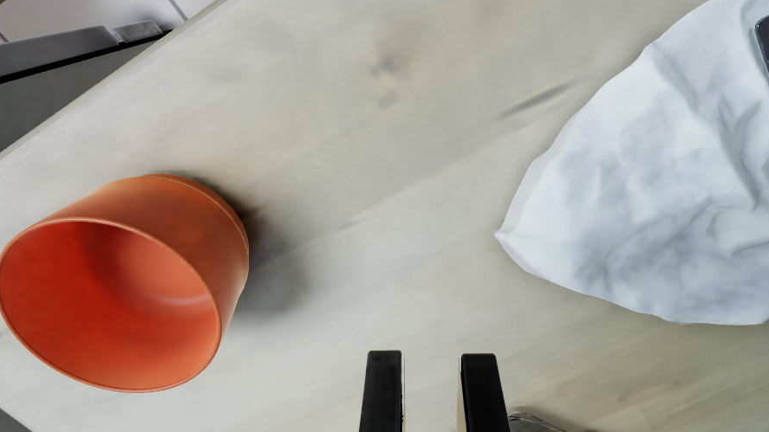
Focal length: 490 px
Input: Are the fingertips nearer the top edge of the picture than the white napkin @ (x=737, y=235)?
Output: no
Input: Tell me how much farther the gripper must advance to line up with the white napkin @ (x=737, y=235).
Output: approx. 97 mm
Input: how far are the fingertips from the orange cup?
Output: approx. 159 mm
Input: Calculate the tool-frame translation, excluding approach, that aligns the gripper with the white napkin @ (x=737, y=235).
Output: right by 128 mm / down by 17 mm
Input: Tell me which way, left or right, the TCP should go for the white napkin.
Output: right
